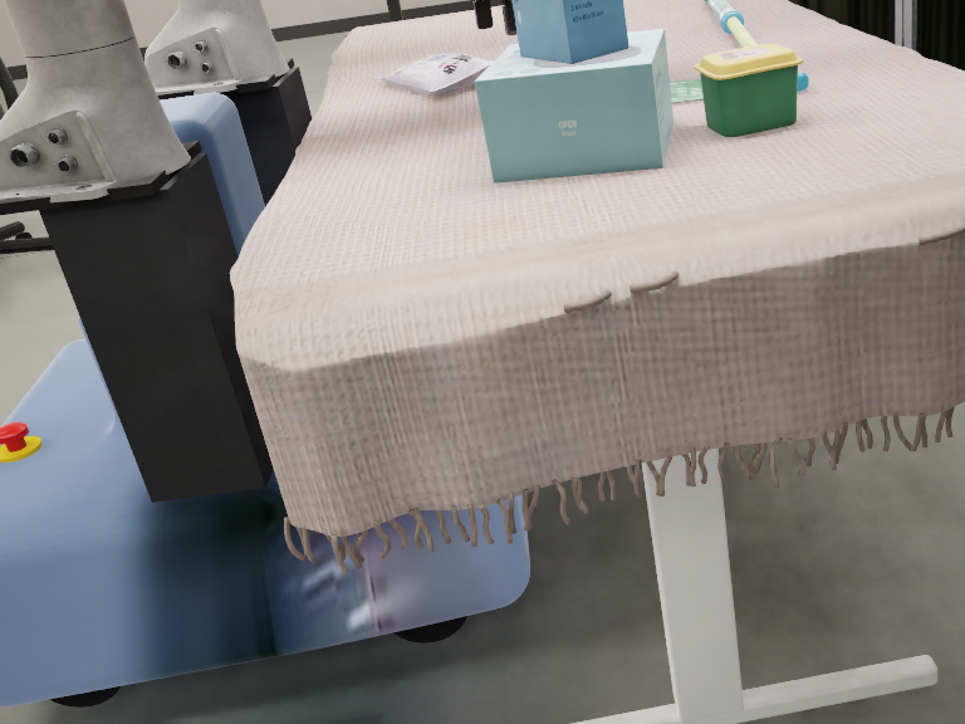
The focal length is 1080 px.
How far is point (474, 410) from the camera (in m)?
0.814
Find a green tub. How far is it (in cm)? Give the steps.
Pixel: (746, 78)
Opposite edges: (703, 99), (797, 80)
Span in the image = √((797 − 703)² + (99 − 80)²) = 96 px
Real span ≈ 9.4 cm
Depth = focal length × real span ÷ span in the image = 1080 × 9.4 ÷ 96 = 105.8 cm
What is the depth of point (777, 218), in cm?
84.5
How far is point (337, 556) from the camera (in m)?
0.826
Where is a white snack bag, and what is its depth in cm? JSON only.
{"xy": [435, 67], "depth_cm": 140.5}
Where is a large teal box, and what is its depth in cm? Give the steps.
Pixel: (631, 104)
Opposite edges: (570, 64), (582, 174)
Span in the image = √((582 − 570)² + (174 − 64)²) = 111 px
Real span ≈ 9.9 cm
Depth = focal length × real span ÷ span in the image = 1080 × 9.9 ÷ 111 = 96.3 cm
